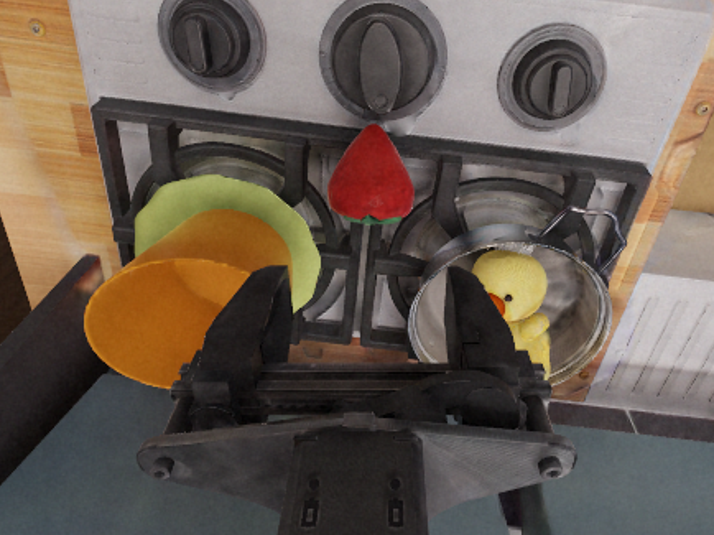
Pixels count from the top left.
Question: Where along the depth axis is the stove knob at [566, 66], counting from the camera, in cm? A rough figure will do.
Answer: 20 centimeters.

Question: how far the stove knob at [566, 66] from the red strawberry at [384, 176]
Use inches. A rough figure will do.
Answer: 4 inches.

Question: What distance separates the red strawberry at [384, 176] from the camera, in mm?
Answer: 220 millimeters.

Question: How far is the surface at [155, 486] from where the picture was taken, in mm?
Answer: 259 millimeters.

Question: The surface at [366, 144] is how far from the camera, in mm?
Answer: 226 millimeters.

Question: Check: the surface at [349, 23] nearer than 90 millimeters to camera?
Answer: No.

